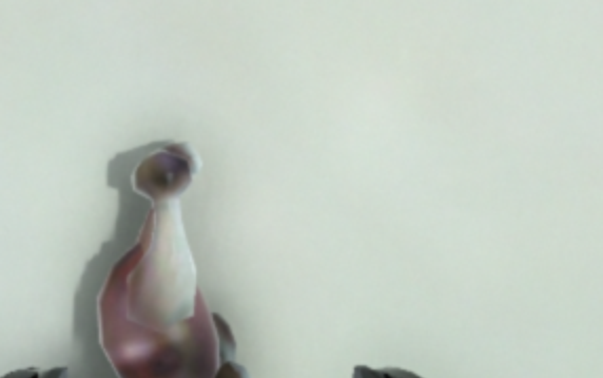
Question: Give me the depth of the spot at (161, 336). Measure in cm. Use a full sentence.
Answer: From the lens, the spot at (161, 336) is about 13.5 cm away.

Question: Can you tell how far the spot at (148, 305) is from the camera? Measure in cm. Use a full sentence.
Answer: Relative to the camera, the spot at (148, 305) sits at a depth of 13.3 cm.

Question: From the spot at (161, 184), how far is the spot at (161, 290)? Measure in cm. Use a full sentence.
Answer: In the real scene, the spot at (161, 184) and the spot at (161, 290) are separated by 1.3 cm, point to point.

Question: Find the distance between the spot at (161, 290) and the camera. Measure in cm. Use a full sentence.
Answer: The estimated depth of the spot at (161, 290) from the camera is 13.2 cm.

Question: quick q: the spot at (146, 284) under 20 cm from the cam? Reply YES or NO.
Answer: YES

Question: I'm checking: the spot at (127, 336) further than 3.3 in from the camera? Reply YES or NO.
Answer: YES

